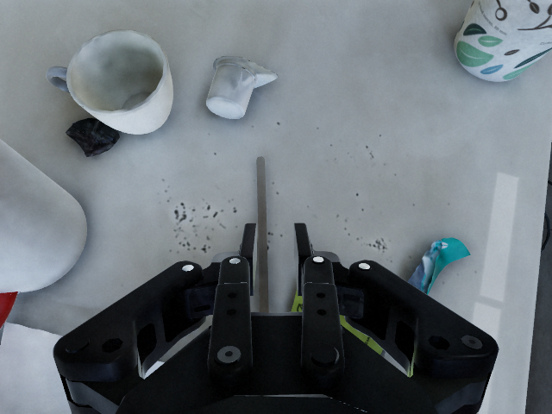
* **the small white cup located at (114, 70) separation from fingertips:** 0.17 m
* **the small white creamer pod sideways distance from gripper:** left: 0.03 m
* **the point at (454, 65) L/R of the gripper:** right
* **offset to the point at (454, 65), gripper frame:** right: 0.14 m, up: 0.09 m and forward: 0.13 m
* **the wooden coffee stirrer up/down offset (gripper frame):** down: 0.03 m
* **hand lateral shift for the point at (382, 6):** right: 0.09 m
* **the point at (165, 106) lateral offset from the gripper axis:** left: 0.07 m
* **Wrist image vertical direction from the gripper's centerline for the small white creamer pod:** up
